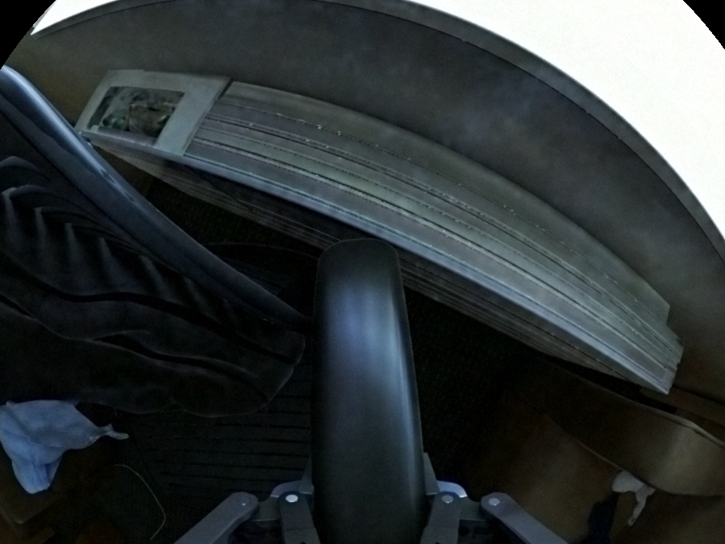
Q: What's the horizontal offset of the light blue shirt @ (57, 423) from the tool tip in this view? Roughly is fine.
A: Around 40 cm to the left.
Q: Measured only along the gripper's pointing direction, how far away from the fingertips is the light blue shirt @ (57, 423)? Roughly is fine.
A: 7 cm in the pointing direction.
